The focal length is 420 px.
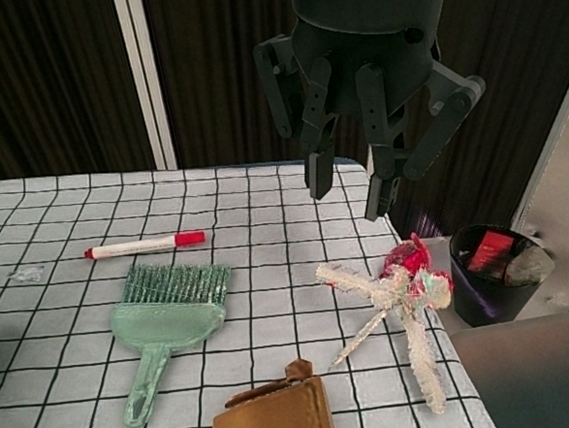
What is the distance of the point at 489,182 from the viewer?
1.176m

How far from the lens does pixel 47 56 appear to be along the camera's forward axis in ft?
2.629

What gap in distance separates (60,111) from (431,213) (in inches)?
37.28

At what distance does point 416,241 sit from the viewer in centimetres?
48.4

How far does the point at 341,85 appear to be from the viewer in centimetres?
23.8

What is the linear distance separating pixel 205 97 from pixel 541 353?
2.577 feet

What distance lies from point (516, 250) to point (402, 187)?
15.66 inches

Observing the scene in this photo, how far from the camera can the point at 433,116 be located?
3.187 ft

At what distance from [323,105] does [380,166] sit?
0.049 m

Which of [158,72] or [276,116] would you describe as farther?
[158,72]

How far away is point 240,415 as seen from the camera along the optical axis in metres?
0.320

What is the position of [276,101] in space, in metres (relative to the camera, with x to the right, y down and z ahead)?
(-0.005, -0.071, 0.271)

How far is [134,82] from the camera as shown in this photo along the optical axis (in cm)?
85.8

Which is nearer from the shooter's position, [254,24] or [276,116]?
[276,116]

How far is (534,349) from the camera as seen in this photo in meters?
0.673

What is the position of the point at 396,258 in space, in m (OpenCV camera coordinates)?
(0.131, 0.052, 0.481)

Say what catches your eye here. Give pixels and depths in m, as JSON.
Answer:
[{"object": "red box", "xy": [485, 261], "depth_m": 1.021}, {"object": "green hand brush", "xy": [173, 324], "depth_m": 0.436}, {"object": "crumpled paper", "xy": [531, 257], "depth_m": 1.008}]

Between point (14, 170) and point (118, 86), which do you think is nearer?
point (118, 86)
